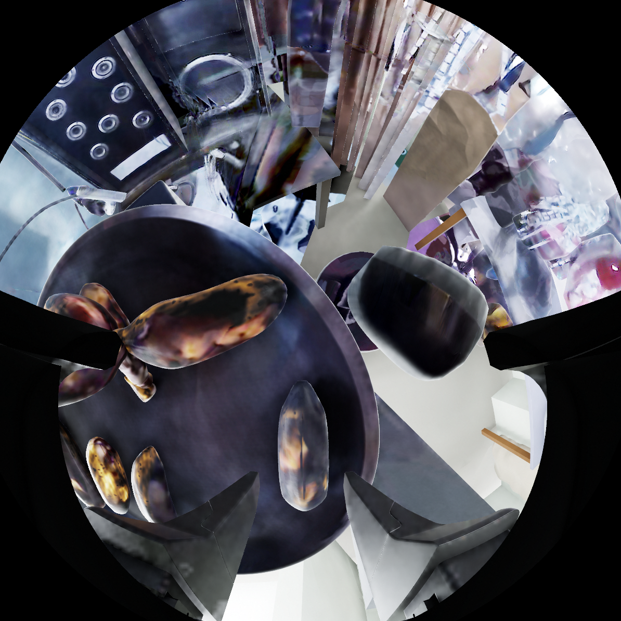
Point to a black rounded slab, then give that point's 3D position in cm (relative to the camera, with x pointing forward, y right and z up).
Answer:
[434,301], at (29.7, 17.3, 1.3)

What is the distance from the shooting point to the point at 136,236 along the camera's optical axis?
0.115 meters

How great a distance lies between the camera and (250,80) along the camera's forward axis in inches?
25.71

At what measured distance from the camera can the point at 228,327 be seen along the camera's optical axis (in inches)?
3.62

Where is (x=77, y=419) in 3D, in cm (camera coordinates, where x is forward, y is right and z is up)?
(11.0, -19.6, -9.1)

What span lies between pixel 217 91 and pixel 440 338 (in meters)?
1.244

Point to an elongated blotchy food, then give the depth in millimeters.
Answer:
[308, 441], 101 millimeters

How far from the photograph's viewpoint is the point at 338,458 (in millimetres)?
119

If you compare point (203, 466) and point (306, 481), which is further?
point (203, 466)

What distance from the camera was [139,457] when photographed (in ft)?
0.332

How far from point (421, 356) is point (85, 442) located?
1.215ft

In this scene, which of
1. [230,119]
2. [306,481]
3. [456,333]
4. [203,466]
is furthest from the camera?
[230,119]

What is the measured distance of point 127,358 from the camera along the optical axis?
0.288ft

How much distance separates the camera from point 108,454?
0.098 metres

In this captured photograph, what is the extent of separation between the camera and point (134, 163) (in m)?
0.750

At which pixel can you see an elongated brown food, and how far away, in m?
(153, 510), 0.090 m

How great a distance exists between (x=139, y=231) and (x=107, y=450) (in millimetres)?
155

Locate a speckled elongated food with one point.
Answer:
[113,469]

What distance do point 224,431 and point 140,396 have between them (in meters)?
0.057

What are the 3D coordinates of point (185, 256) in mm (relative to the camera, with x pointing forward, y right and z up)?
(121, -73, 32)

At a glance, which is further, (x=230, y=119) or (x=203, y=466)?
(x=230, y=119)
